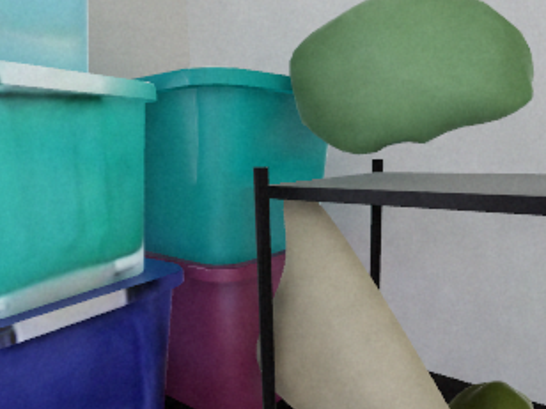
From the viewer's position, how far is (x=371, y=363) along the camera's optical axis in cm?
54.1

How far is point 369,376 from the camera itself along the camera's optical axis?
0.541m

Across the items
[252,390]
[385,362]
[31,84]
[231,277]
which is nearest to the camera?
[31,84]

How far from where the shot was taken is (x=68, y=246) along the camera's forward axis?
0.556 meters

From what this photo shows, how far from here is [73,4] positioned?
588 mm

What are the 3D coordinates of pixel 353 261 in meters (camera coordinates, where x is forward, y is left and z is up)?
(0.584, -0.109, -0.078)

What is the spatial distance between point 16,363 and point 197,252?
29.3cm

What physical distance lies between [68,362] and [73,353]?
12 mm

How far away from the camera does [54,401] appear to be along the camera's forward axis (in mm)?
537

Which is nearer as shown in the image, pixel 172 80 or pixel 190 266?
pixel 172 80

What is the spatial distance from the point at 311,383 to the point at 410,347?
15.3cm

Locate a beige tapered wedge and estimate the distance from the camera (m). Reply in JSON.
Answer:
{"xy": [355, 390], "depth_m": 0.552}

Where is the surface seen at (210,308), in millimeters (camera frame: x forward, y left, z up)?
(709, 103, -173)

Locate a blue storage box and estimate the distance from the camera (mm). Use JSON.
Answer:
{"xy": [41, 390], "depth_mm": 522}

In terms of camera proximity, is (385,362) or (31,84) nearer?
(31,84)

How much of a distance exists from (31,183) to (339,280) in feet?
1.279

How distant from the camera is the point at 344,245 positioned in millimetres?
593

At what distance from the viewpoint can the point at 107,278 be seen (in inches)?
24.02

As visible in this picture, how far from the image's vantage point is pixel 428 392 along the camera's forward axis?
1.721 ft
